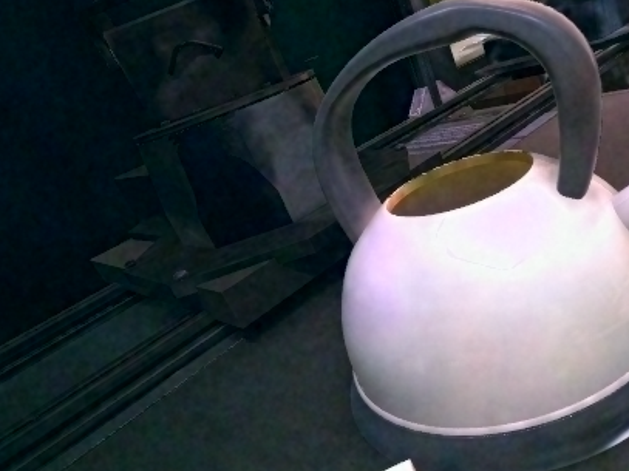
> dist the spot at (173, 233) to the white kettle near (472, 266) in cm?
32.7 cm
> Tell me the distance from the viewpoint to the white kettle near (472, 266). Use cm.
14.1 cm
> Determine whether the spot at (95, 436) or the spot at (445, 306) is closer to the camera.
the spot at (445, 306)
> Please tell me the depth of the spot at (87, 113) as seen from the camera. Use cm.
52.5 cm
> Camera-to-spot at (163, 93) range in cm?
35.7 cm
